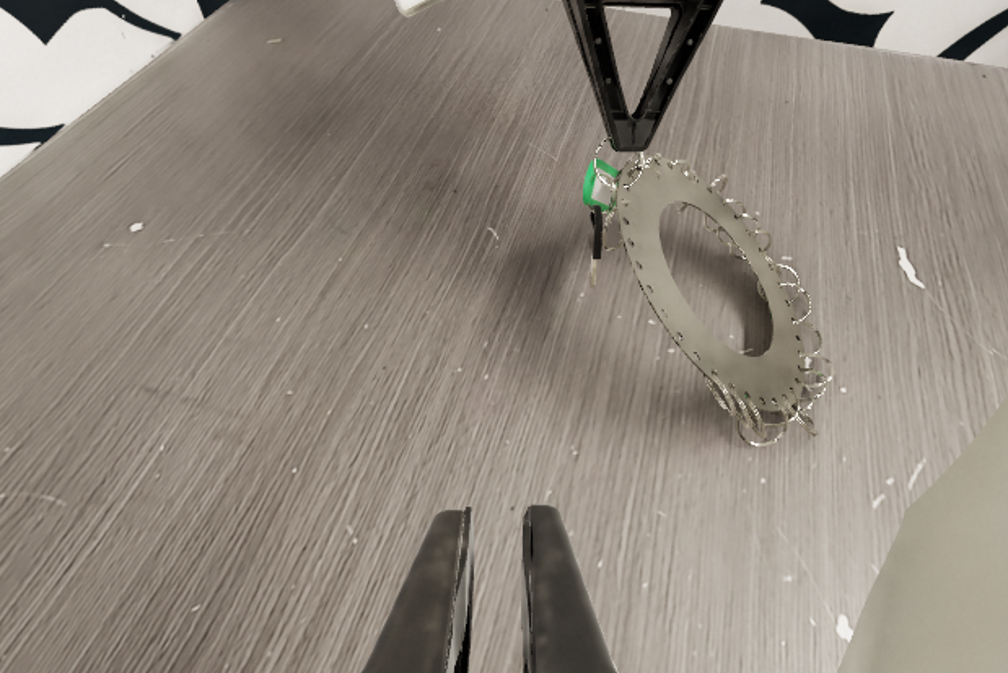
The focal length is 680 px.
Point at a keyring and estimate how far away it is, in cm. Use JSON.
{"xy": [645, 202], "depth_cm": 31.4}
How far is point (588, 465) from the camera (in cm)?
31.1
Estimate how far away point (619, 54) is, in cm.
56.1
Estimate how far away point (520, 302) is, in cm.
37.6
